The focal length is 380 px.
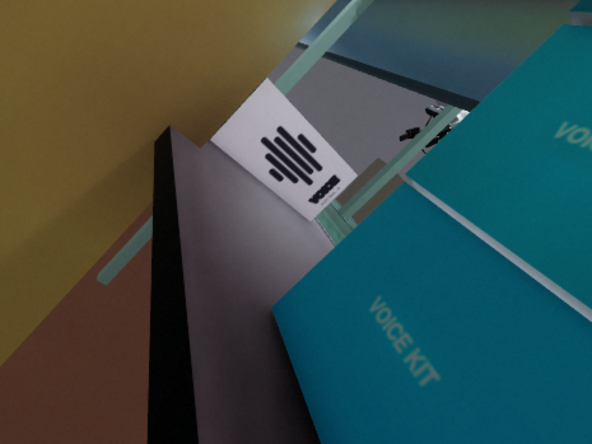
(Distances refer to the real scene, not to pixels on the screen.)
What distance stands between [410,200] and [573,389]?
0.110 m

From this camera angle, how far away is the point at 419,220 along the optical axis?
0.194 metres

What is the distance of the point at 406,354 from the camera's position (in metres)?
0.160

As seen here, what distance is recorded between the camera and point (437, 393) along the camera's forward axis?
0.144 meters

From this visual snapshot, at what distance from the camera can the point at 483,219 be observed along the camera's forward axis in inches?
6.58

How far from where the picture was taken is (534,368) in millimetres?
129

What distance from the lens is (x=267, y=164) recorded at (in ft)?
1.805

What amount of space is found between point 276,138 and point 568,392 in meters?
0.460

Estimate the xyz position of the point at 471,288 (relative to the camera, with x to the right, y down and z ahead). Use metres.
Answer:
(0.072, 0.027, 0.157)

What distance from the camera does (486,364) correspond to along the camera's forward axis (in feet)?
0.454

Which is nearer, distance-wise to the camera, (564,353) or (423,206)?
(564,353)

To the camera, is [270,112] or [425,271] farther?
[270,112]

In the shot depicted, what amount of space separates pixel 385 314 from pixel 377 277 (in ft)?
0.068

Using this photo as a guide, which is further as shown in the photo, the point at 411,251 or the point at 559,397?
the point at 411,251

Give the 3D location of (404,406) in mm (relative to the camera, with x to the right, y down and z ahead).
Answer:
(42, 71, 150)

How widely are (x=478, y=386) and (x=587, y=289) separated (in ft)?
0.159

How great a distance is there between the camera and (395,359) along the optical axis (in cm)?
16.2

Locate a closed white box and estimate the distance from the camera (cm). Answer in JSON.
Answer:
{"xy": [292, 173], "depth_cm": 57.4}
